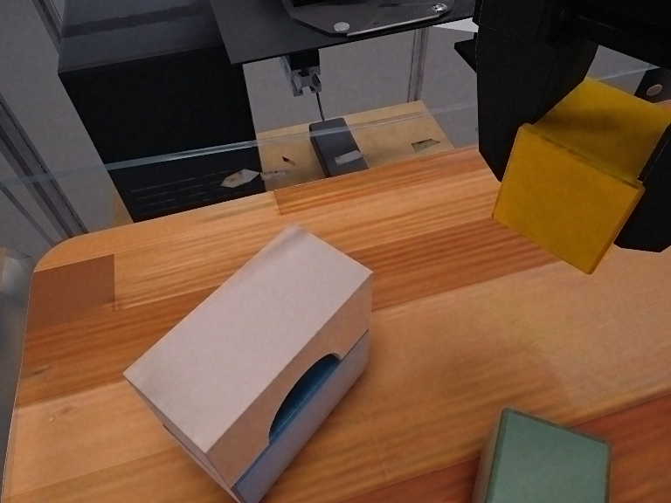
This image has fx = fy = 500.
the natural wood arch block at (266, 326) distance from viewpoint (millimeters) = 124
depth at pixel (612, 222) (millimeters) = 105
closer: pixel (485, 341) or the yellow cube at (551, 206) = yellow cube at (551, 206)
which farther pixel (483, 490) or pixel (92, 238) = pixel (92, 238)
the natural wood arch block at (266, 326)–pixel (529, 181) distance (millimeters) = 72
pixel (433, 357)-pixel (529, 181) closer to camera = pixel (529, 181)
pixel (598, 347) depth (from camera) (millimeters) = 183
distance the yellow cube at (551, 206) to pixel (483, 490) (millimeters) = 77
